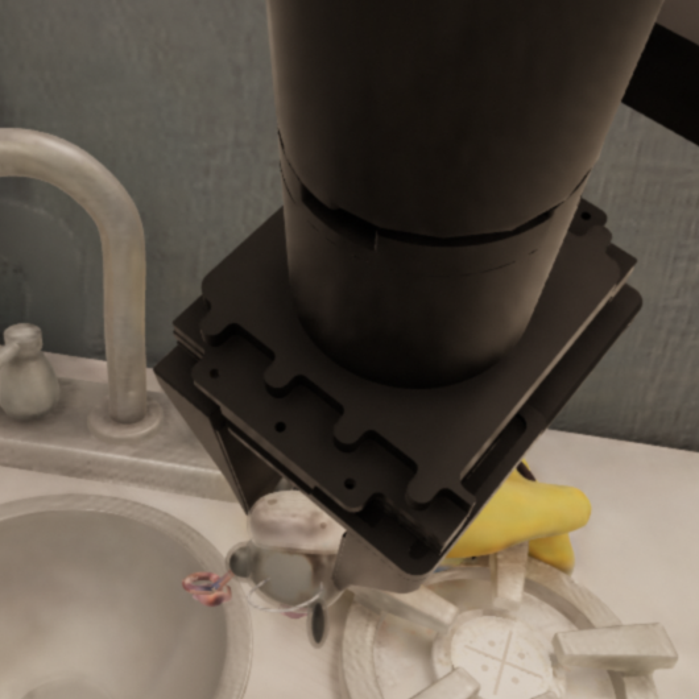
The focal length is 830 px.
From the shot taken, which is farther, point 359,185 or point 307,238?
point 307,238

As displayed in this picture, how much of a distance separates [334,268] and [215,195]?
286 millimetres

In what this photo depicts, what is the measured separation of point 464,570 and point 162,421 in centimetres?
16.5

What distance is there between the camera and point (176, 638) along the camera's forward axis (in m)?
0.380

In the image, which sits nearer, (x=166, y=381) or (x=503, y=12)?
(x=503, y=12)

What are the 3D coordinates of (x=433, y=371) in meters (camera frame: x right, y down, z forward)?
(0.017, 0.005, 0.174)

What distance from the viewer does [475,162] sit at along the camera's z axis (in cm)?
11.6

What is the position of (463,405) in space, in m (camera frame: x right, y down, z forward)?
(0.025, 0.012, 0.180)

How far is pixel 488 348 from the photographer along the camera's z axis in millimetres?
173

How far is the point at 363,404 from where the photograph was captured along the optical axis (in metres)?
0.179

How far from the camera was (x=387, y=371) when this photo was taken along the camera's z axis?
175 mm

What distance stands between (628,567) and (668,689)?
6.5 cm

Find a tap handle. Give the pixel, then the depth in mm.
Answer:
(24, 359), 397 mm

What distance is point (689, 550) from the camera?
0.422 m

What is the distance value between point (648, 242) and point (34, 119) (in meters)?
0.309

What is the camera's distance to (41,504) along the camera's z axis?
385 millimetres

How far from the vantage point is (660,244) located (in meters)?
0.418

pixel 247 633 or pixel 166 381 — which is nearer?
pixel 166 381
